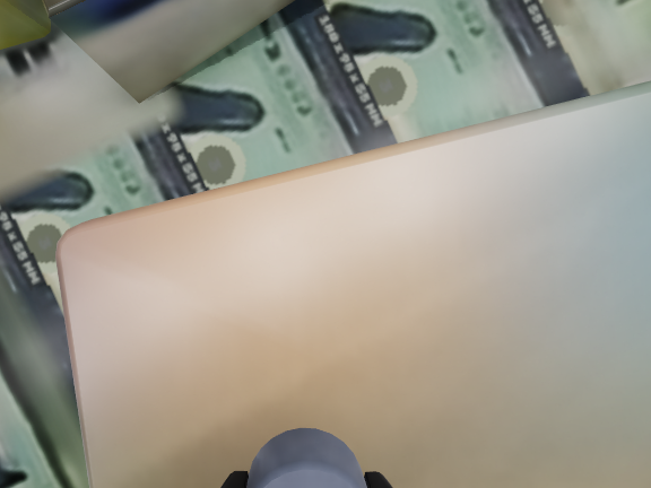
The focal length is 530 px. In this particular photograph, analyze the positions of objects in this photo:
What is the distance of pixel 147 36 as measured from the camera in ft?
0.68

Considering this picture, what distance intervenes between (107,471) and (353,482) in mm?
124

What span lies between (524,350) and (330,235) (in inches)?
2.95

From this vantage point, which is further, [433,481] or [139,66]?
[139,66]

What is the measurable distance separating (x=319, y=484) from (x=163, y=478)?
11.2 cm

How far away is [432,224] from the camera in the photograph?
0.588ft

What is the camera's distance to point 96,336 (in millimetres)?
174

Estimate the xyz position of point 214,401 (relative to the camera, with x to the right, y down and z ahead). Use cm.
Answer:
(-3.8, 5.3, 17.6)

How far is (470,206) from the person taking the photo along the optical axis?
7.07 inches

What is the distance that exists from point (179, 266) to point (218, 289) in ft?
0.05

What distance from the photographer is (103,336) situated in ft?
0.57

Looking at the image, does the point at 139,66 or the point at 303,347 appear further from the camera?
the point at 139,66

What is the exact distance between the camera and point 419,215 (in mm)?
179

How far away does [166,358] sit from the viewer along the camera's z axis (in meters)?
0.17

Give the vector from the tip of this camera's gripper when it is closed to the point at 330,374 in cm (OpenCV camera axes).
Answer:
(0.5, -0.5, 7.6)

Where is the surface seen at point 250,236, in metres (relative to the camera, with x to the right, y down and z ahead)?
(-0.025, -0.002, 0.177)

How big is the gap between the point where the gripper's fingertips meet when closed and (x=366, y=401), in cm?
7.9

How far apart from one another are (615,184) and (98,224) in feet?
0.57

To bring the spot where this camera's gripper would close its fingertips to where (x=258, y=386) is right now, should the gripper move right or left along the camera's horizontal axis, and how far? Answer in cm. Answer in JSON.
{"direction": "left", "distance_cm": 1.9}

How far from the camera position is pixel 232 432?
0.18m

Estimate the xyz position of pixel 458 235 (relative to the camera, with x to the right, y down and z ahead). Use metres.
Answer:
(0.044, -0.003, 0.180)

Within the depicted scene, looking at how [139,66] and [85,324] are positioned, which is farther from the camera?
[139,66]

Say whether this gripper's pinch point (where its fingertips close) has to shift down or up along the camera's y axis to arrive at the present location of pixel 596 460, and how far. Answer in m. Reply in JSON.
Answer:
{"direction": "down", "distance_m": 0.023}

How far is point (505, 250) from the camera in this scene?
0.18m

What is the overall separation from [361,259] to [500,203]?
50 millimetres
